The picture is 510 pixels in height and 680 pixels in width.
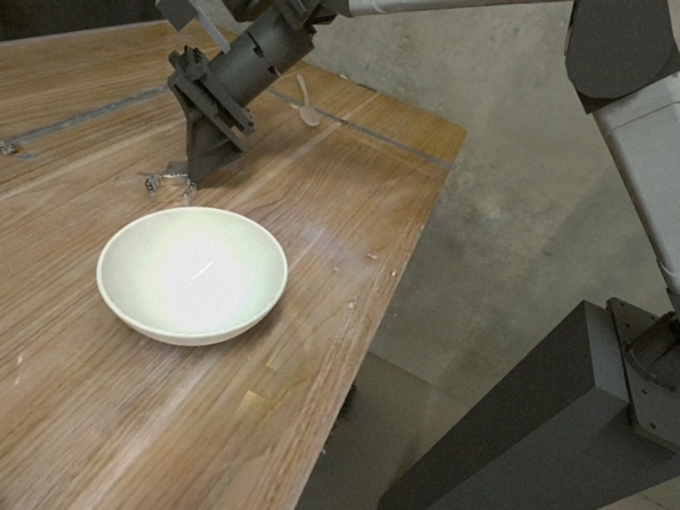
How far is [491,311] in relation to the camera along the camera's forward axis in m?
1.092

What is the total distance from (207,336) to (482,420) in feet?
1.783

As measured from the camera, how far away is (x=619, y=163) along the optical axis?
33.0 centimetres

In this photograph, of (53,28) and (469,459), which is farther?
(53,28)

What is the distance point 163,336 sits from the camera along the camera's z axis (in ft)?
0.845

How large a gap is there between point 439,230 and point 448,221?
0.036 m

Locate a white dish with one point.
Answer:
(185, 292)

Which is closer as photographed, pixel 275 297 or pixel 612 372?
pixel 275 297

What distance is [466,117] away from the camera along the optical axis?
841 millimetres

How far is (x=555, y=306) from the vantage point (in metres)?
1.005

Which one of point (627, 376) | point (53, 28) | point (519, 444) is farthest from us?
point (53, 28)

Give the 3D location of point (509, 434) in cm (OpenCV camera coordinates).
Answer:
(23.3, 24.6, 53.0)

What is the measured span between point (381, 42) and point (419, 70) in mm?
101

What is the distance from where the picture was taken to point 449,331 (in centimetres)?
119.6

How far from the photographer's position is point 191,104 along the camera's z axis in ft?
1.302

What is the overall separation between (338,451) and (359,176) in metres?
0.893

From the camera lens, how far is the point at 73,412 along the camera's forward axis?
266 mm

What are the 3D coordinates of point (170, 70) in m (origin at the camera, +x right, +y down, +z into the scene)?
(-0.307, -0.334, 0.700)
